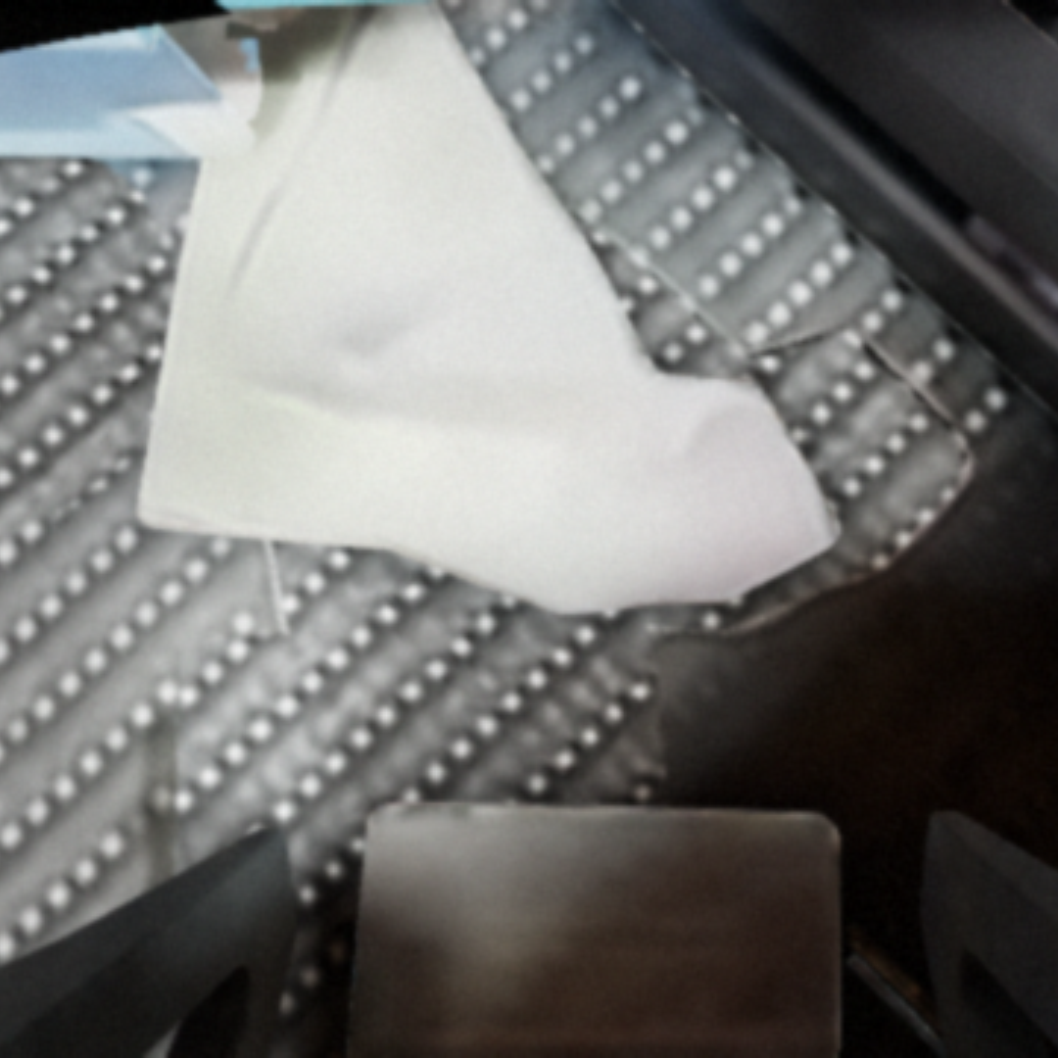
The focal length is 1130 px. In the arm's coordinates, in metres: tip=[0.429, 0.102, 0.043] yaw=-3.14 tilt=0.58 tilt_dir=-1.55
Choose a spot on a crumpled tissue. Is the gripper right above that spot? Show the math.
Crumpled tissue: pixel (539, 427)
Spot straight below the gripper: (606, 865)
Offset right in the picture ≈ -0.009 m
Offset up in the picture ≈ 0.052 m
Picture right, in the arm's axes = (cos(yaw), sin(yaw)) = (cos(-3.14), sin(-3.14)) = (-1.000, -0.002)
Picture up, in the arm's axes = (-sin(yaw), cos(yaw)) = (0.002, -1.000)
Move = offset right · picture right + offset up · picture up = -0.009 · (-1.000, -0.002) + 0.052 · (0.002, -1.000) = (0.009, -0.052) m
Target = tip + move = (0.429, 0.102) + (0.009, -0.052) = (0.438, 0.050) m
Length of the move = √(0.009² + (-0.052)²) = 0.053 m
Lined up (within 0.02 m)? 0.053 ≥ 0.02, so no
